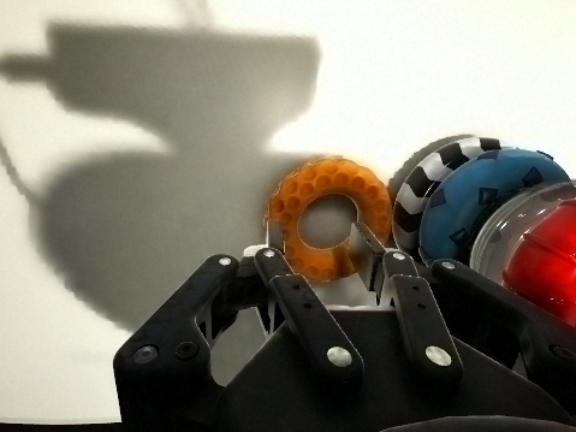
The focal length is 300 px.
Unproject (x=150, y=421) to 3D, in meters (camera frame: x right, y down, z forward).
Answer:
(-0.035, 0.051, 0.075)

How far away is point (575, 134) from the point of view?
22.8 cm

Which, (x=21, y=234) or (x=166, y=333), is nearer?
(x=166, y=333)

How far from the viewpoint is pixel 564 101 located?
217 mm

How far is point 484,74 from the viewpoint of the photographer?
19.8cm

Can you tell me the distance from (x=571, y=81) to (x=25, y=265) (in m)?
0.39

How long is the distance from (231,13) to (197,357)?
17.1 centimetres

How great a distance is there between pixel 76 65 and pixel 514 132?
0.29 meters

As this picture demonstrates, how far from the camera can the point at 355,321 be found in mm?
96

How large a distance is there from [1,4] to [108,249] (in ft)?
0.48

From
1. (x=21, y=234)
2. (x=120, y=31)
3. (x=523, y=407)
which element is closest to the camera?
(x=523, y=407)

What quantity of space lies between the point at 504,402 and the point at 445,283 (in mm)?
53

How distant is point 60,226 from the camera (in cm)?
18.2

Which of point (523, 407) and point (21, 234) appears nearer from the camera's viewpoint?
point (523, 407)

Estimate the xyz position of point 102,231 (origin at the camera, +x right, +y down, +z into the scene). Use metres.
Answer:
(-0.124, 0.009, 0.189)

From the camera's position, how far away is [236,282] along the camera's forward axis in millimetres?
117

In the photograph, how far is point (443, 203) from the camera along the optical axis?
175 mm

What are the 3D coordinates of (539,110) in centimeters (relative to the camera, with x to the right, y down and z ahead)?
(17.4, -7.6, 21.6)

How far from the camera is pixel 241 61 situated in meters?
0.17

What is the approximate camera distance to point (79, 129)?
16.4cm

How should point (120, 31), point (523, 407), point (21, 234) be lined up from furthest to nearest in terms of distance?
point (21, 234), point (120, 31), point (523, 407)

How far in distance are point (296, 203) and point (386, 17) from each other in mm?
124
